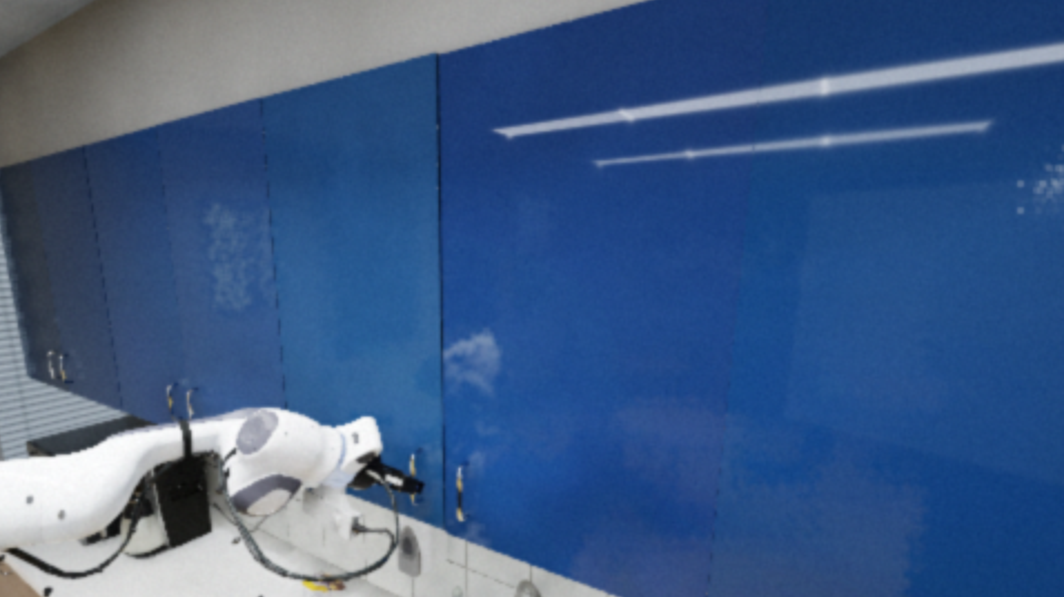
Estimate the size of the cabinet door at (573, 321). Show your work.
Actual span ~ 83.2 cm
Opposite edges: (548, 572), (605, 11)
Apparent span = sqrt((605 - 548)**2 + (572 - 11)**2) = 564 px
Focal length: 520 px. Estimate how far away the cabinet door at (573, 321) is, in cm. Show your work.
Depth = focal length * actual span / apparent span = 520 * 83.2 / 564 = 76.7 cm
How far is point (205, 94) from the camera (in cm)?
121.4
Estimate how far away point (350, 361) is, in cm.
106.6
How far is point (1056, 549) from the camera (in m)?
0.525
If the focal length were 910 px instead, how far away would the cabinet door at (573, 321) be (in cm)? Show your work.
Depth = focal length * actual span / apparent span = 910 * 83.2 / 564 = 134.2 cm
